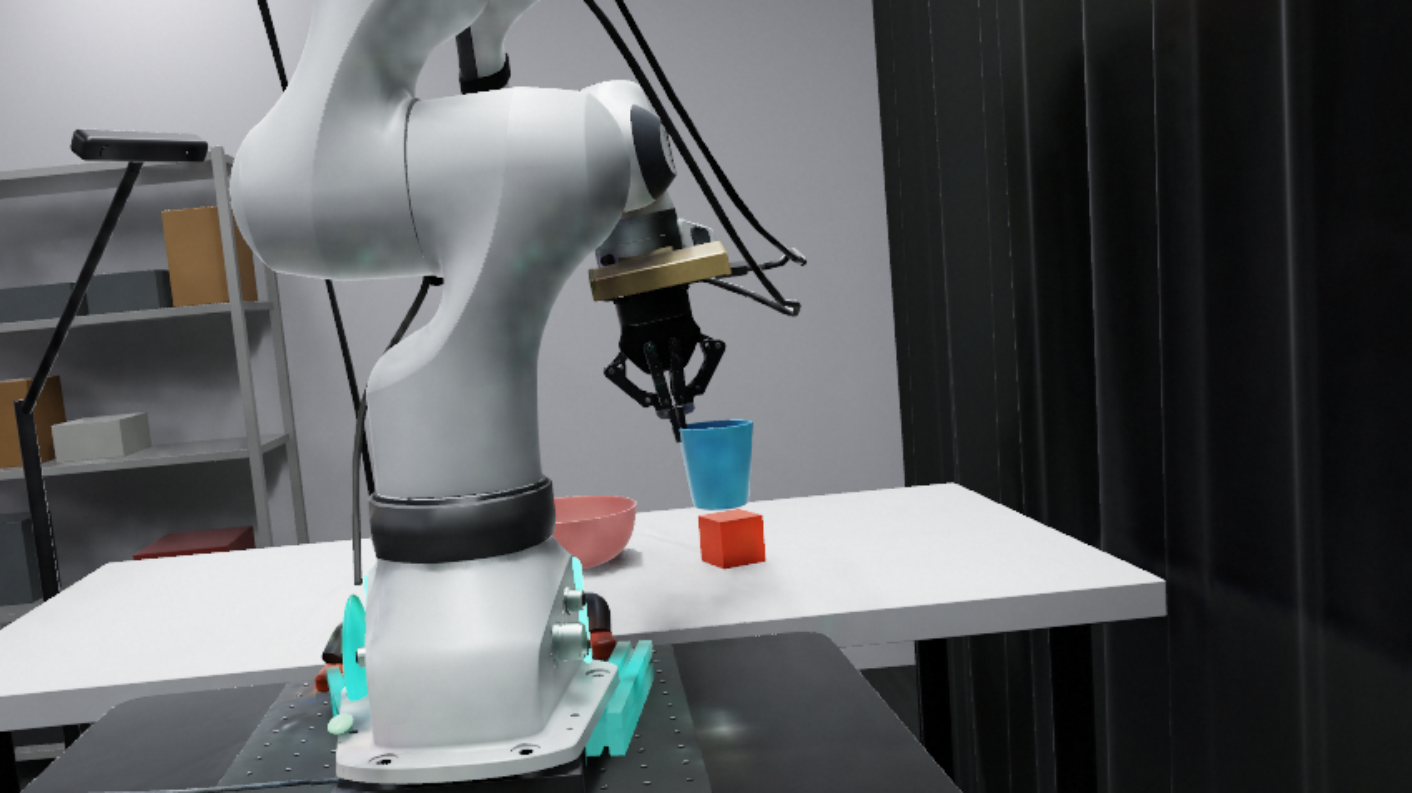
Can the hand, opened 0.1 m, get around the blue cup? Answer in JSON.
=> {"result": true}
Estimate the camera's range to the red cube. In meters, please. Answer in JSON.
=> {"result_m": 1.31}
Determine the distance from the blue cup @ <715, 441> to the red cube @ <715, 529>. In meters, please. Answer in JSON.
=> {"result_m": 0.17}
